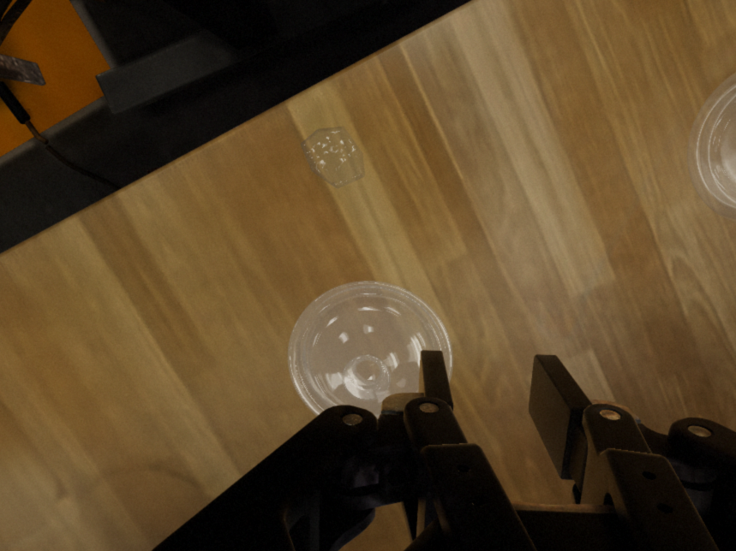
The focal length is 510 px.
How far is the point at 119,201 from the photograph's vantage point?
289 millimetres

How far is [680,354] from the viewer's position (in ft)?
0.921

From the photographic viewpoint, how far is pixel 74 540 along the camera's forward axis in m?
0.345

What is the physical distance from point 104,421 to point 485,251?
10.01 inches

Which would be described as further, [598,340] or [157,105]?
[157,105]

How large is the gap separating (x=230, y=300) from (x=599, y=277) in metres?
0.209

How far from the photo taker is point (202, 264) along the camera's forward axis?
0.293 metres

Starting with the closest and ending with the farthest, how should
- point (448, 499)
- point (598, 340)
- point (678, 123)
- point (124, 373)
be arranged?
point (448, 499)
point (678, 123)
point (598, 340)
point (124, 373)

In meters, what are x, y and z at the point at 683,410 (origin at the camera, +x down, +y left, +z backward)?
(0.079, -0.185, -0.288)

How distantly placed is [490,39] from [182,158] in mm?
173

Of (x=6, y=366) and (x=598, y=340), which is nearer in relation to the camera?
(x=598, y=340)

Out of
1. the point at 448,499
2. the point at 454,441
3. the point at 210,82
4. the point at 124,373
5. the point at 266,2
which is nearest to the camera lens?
the point at 448,499

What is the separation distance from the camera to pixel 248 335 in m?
0.301

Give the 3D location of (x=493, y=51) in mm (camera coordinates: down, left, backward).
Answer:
(-113, -64, -254)

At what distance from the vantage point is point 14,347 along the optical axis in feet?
1.036

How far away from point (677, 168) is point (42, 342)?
373mm

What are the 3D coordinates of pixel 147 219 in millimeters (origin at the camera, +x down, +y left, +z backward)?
(-31, 122, -290)

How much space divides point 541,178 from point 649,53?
0.079 m

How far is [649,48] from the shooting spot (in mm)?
247

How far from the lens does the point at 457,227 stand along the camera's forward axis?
27.6 cm

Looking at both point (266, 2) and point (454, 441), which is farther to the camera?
point (266, 2)

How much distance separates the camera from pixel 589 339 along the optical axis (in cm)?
28.3

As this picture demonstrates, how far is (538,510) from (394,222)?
200 millimetres
